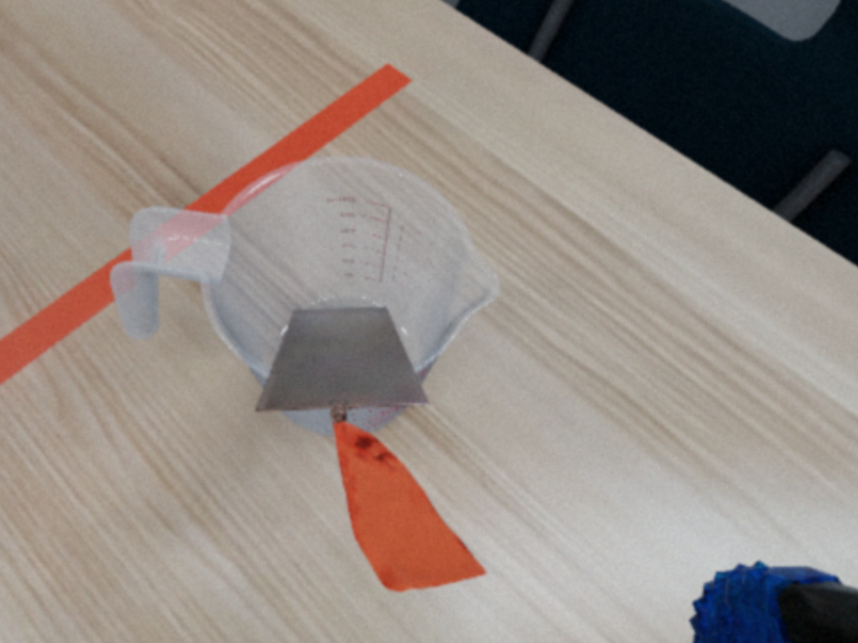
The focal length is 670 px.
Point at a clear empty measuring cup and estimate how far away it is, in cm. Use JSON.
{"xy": [331, 244], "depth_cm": 29.0}
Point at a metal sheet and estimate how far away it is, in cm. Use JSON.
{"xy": [365, 372], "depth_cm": 20.1}
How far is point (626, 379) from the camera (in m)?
0.303
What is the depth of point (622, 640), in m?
0.255
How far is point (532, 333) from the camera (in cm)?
31.4
